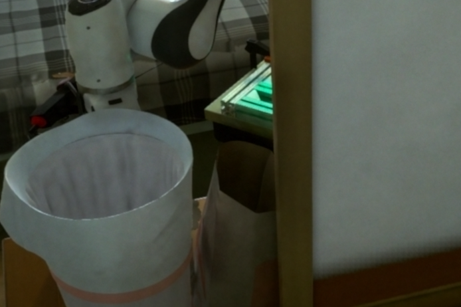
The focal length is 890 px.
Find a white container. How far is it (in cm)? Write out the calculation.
Location: (136, 296)
Endpoints: (18, 243), (191, 243)
Apparent size = 191 - 18 = 173 px
Actual size ≈ 22.9 cm
Depth = focal length · actual size / apparent size = 890 · 22.9 / 173 = 117.8 cm
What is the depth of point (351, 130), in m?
1.106
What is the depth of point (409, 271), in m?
1.298
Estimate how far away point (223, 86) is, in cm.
270.7
